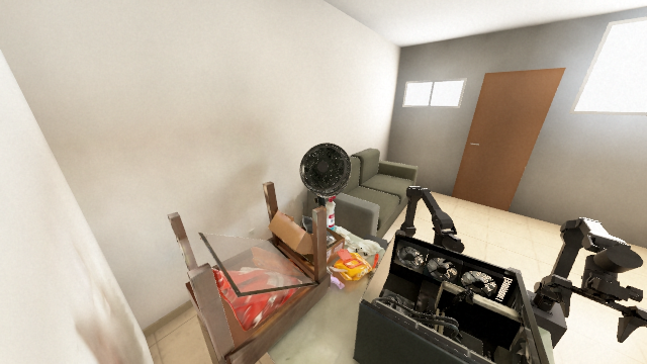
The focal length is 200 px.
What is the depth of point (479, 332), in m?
0.66
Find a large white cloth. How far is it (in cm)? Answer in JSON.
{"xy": [367, 248], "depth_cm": 120.4}
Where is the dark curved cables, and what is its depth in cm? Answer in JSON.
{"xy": [440, 324], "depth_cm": 56.7}
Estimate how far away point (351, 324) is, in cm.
79.4
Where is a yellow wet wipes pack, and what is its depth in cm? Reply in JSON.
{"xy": [347, 258], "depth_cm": 107.2}
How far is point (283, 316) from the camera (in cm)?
72.1
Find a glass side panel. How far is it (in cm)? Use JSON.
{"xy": [251, 274], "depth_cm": 67.9}
